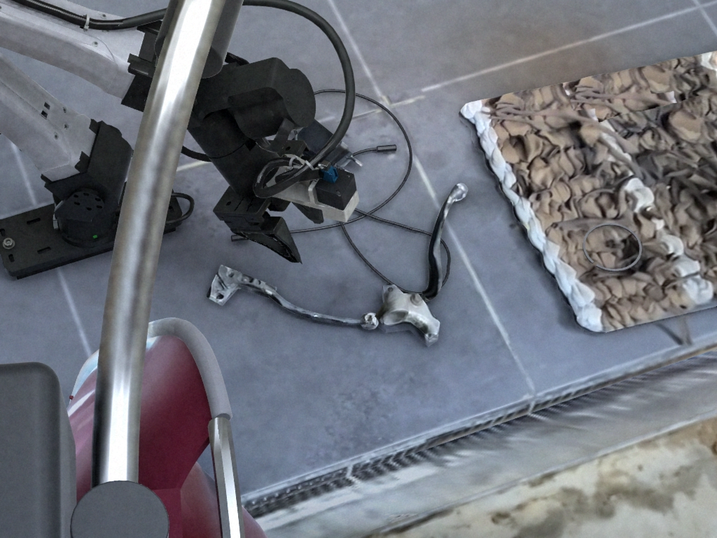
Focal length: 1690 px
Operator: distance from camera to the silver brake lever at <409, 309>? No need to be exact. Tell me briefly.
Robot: Somewhere near 6 ft.
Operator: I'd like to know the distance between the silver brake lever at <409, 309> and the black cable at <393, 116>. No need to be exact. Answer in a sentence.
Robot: I get 1 ft.
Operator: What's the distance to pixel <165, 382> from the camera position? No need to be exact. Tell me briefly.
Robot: Estimated at 3 ft.
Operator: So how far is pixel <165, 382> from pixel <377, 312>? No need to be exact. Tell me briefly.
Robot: Straight line: 3 ft.
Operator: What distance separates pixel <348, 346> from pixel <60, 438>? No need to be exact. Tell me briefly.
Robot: Roughly 3 ft in a straight line.
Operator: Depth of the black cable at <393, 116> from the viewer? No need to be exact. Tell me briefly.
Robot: Estimated at 6 ft.
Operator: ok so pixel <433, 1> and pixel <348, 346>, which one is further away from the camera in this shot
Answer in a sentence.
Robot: Pixel <433, 1> lies farther out.
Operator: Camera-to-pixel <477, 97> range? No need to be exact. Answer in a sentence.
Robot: I'd say 6 ft.
